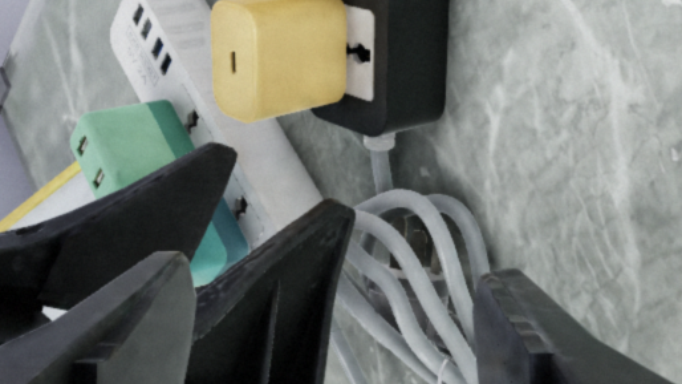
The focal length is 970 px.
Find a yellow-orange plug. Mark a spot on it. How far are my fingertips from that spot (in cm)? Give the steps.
Where the fingertips would meet: at (333, 243), depth ~ 14.7 cm
Yellow-orange plug: at (300, 55), depth ~ 34.5 cm
Forward = object depth - fingertip depth = 34.5 - 14.7 = 19.8 cm
Right of the fingertips ~ -2.2 cm
Down from the fingertips ~ -4.3 cm
Distance = sqrt(forward**2 + right**2 + down**2) = sqrt(19.8**2 + (-2.2)**2 + (-4.3)**2) = 20.4 cm
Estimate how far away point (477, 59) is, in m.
0.36
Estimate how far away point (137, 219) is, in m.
0.37
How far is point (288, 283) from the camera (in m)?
0.32
